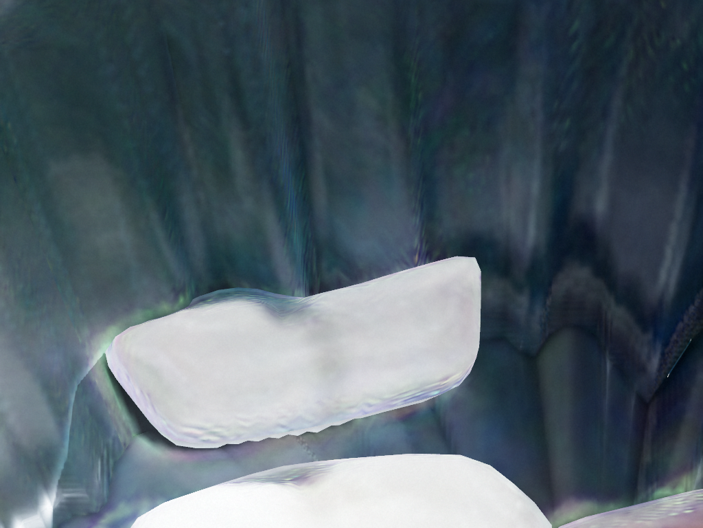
Q: distance between the white slab near (359, 333) and point (290, 47)?
70 mm.
What's the range from the camera to the white slab near (359, 333)?
338 mm.
distance from camera to point (634, 133)?
384 mm.
